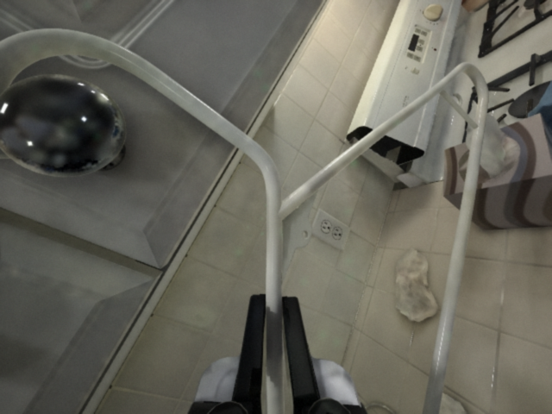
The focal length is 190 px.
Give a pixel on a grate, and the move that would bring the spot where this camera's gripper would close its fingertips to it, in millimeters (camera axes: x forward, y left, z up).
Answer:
(493,6), offset (526, -723, 715)

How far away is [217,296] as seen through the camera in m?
0.36

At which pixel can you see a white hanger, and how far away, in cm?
(72,42), 6.5 cm

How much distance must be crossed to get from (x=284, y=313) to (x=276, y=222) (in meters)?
0.04

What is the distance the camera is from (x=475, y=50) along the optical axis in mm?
603

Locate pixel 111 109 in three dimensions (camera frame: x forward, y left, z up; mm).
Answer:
(60, 53, 31)

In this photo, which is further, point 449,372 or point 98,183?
point 449,372

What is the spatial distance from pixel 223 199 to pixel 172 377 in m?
0.33

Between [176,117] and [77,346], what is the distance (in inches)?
3.90

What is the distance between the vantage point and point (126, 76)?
81 millimetres

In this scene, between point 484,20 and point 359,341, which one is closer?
point 359,341

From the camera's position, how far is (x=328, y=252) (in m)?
0.47

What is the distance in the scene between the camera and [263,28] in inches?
4.33

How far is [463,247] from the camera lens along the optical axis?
13.0cm

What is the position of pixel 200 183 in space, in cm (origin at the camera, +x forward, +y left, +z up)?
(9.2, 3.7, 1.2)

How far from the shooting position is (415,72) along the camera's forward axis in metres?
0.49

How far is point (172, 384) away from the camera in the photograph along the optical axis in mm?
324

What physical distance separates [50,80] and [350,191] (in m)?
0.54

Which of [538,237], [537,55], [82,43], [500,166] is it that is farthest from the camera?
[537,55]
